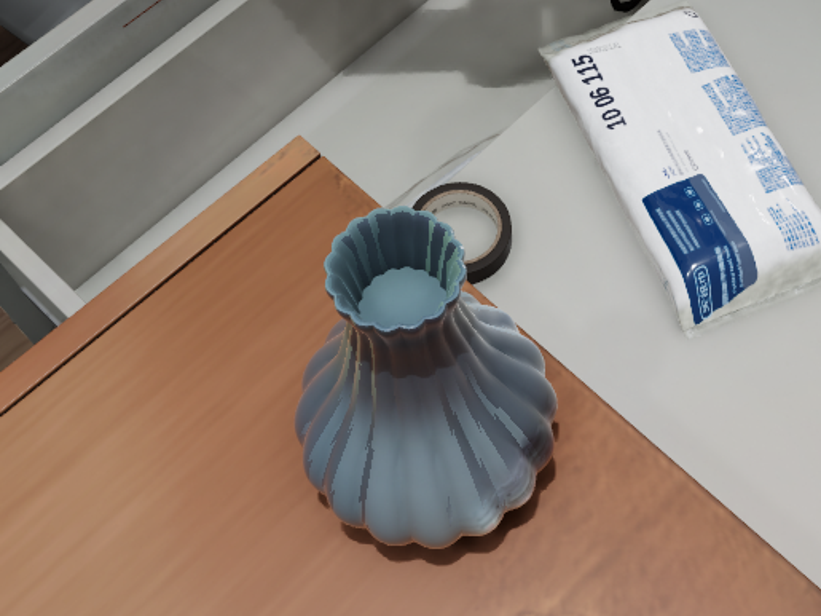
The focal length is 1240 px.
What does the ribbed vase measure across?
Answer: 97 mm
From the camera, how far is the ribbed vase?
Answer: 429 mm
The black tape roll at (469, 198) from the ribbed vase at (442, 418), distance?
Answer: 321 mm
